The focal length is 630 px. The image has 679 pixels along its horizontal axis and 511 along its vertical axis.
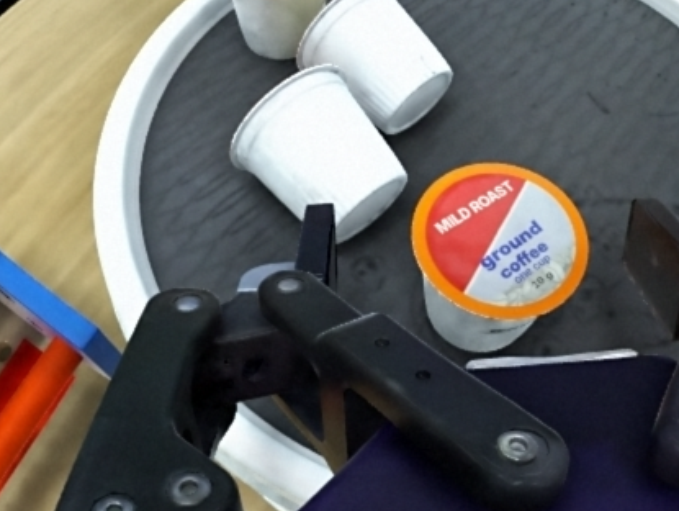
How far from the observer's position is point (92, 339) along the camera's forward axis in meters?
0.300

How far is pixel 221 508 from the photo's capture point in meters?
0.073

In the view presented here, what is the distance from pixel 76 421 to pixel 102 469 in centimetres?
32.8

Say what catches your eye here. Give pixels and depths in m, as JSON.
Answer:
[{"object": "white container", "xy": [478, 230], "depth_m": 0.171}]

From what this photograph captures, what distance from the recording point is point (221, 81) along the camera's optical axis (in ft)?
0.847

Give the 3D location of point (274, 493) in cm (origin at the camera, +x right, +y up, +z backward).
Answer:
(-2.0, -7.3, -18.4)

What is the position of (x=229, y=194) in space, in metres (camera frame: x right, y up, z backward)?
(-0.041, 0.022, -0.231)

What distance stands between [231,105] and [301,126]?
0.070 m

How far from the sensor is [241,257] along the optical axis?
8.57 inches

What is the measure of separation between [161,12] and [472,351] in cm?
48.3

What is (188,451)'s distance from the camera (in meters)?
0.081

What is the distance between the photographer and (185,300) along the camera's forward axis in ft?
0.370

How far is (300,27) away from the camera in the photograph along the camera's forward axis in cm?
24.7

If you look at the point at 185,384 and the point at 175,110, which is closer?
the point at 185,384

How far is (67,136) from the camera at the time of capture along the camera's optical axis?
1.568 ft

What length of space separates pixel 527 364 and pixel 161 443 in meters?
0.057

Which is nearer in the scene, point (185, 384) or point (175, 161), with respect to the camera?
point (185, 384)
